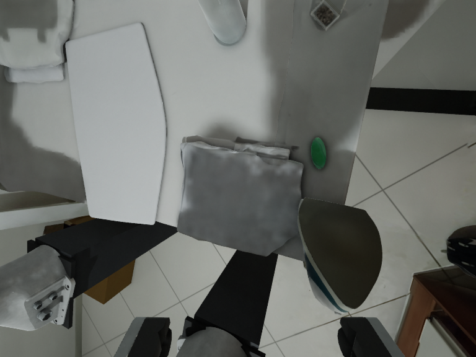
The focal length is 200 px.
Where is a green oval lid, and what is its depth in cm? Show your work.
Position in the image: (318, 151)
Edges: (318, 137), (318, 169)
Size in pixels = 169 − 137 = 32 px
Real size ≈ 6.2 cm
Depth = focal length × real size / size in pixels = 200 × 6.2 / 32 = 38.8 cm
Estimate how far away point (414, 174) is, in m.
1.087
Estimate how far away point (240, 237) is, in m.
0.426
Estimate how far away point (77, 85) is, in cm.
54.5
